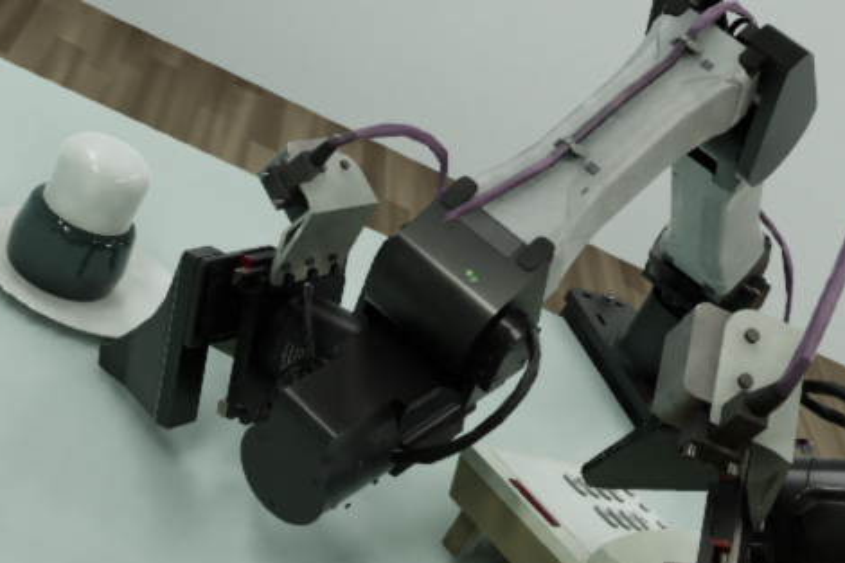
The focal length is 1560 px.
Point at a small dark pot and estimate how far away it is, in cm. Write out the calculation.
Pixel: (90, 268)
Endpoints: (12, 221), (123, 274)
Size in the image = √((123 − 12)² + (274 − 221)²) = 123 px
Physical size ≈ 7.1 cm
Distance from the camera = focal length × physical size ÷ size in the image = 1560 × 7.1 ÷ 123 = 90.0 cm
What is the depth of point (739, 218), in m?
1.048
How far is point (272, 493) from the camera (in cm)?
77.8
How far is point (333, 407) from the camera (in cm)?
74.9
